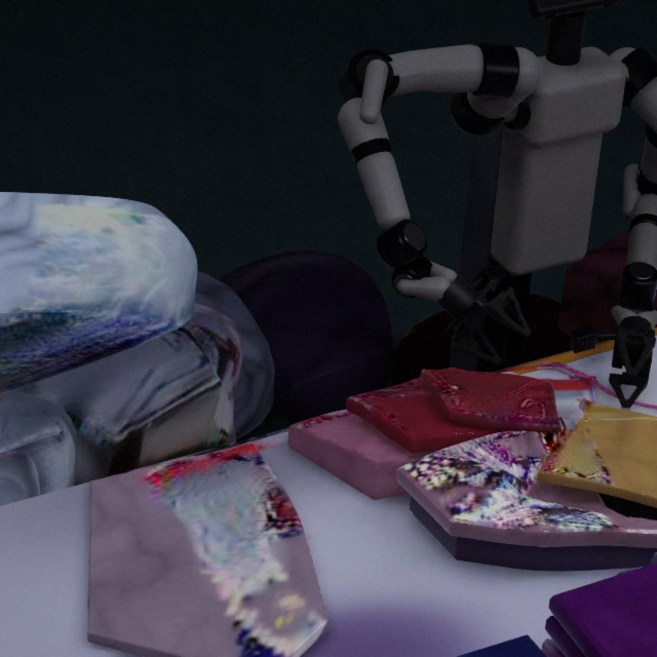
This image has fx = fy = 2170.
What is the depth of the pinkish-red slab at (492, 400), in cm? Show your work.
True span: about 20.7 cm
Endpoints: (432, 396), (556, 405)
Apparent span = sqrt((556 - 432)^2 + (405 - 396)^2) = 124 px
Distance = focal length * true span / apparent span = 2170 * 20.7 / 124 = 362.2 cm
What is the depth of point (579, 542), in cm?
335.8
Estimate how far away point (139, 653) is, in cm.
319.1
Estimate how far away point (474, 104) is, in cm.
371.2
